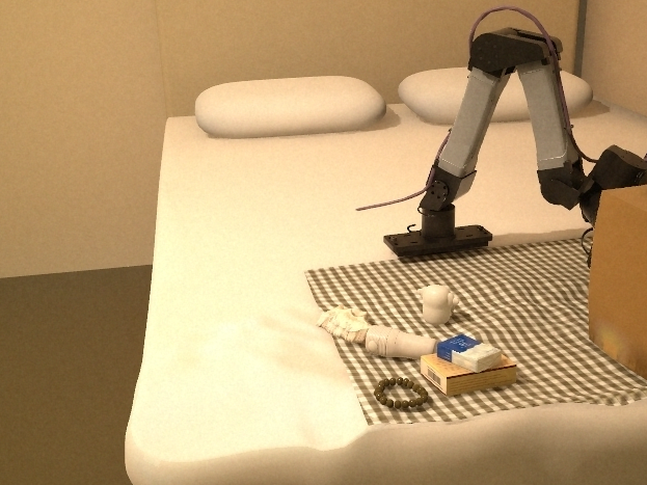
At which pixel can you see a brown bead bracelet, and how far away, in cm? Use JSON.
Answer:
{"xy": [423, 399], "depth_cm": 108.3}

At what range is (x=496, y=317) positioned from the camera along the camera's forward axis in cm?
133.4

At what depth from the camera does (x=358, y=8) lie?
287.1cm

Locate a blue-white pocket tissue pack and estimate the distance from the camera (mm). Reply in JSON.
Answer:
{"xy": [458, 353], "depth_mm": 1123}

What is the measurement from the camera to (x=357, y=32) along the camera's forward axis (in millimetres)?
2900

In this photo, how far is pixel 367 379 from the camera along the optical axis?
114.4cm

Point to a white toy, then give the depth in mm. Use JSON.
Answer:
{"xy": [437, 302], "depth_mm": 1317}

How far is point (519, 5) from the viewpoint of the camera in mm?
2954

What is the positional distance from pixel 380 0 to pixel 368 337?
191.1 centimetres

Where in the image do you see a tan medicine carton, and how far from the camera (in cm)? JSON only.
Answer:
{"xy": [443, 376], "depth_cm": 110.4}

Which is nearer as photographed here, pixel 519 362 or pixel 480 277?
pixel 519 362

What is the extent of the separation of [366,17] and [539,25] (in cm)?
159.3

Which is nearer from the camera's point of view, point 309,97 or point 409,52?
point 309,97

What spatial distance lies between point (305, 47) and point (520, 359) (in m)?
1.90

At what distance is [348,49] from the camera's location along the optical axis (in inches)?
114.81

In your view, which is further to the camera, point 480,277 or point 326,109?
point 326,109

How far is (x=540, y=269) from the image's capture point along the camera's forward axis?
4.984 ft

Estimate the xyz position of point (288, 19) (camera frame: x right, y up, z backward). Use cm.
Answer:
(-11.9, 75.2, -284.7)

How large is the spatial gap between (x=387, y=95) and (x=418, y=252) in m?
1.53

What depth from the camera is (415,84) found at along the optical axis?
2735 mm

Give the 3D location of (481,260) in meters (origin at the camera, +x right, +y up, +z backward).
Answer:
(0.295, -0.033, -1.579)
